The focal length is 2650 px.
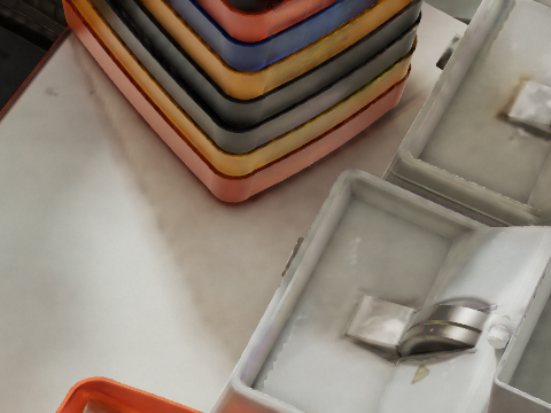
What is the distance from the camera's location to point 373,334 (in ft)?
5.734

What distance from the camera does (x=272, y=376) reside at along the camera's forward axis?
5.690ft

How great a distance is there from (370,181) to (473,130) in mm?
92

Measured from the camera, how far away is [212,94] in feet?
5.969

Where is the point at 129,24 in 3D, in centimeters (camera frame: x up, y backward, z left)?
(12.9, -187.1, 10.3)

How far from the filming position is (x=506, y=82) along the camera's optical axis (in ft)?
6.121

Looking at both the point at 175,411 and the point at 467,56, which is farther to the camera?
the point at 467,56

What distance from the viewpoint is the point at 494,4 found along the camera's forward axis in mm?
1886

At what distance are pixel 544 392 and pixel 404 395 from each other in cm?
9.5

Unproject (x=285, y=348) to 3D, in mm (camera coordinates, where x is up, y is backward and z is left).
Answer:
(-93, -1746, -6)

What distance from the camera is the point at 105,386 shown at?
172.9 centimetres

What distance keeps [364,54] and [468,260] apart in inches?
7.15

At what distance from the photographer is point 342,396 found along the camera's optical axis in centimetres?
173.0

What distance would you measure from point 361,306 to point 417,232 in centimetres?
7.4

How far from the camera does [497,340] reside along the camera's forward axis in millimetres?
1663

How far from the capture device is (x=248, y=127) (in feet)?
6.010

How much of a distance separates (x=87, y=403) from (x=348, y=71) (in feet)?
1.014

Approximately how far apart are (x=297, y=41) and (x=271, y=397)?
0.243 meters

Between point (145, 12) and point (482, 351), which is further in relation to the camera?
point (145, 12)

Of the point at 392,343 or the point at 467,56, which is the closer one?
the point at 392,343

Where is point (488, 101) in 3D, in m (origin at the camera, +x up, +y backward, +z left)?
(0.074, -1.856, -0.149)
